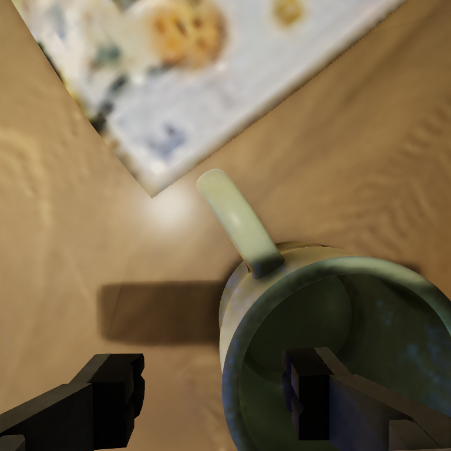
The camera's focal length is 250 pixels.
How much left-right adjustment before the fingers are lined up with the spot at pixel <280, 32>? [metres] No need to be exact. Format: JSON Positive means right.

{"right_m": 0.04}

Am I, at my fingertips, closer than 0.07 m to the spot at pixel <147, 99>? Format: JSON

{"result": false}

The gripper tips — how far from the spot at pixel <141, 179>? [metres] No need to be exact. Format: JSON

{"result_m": 0.13}

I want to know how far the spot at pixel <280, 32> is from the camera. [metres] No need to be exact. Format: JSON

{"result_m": 0.17}

